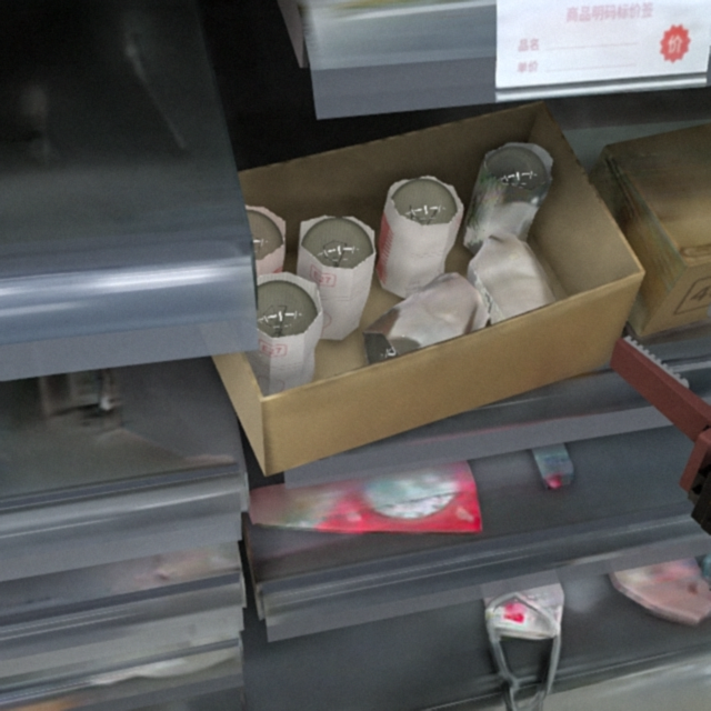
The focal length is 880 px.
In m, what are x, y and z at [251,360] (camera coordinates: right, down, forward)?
(-0.063, 0.003, 0.539)

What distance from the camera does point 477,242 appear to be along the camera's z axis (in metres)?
0.660

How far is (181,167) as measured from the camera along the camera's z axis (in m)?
0.462

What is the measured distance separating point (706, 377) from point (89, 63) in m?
0.472

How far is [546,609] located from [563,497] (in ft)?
1.475

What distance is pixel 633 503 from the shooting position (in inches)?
37.44

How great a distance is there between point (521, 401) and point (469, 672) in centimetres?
79.3

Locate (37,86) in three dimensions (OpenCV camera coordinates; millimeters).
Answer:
(-175, -148, 484)

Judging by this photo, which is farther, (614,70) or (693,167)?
(693,167)

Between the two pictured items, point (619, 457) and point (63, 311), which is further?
point (619, 457)

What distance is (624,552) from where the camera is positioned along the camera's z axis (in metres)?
0.939

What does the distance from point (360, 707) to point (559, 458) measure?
51.7 cm

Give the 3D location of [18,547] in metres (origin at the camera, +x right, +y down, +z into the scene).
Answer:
(-0.233, 0.132, 0.610)

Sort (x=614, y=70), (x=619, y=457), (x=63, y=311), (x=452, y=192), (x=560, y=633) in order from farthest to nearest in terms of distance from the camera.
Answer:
(x=560, y=633)
(x=619, y=457)
(x=452, y=192)
(x=63, y=311)
(x=614, y=70)

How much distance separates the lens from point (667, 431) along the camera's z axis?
1010mm

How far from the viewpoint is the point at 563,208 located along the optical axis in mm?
635

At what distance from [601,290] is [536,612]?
90.8 centimetres

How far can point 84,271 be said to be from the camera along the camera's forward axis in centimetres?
42.1

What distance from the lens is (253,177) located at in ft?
1.894

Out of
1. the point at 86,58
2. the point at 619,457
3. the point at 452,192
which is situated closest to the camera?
the point at 86,58

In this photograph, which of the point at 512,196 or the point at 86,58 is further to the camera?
the point at 512,196

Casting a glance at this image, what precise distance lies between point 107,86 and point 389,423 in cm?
26.1

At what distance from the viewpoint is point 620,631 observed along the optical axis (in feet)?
4.411
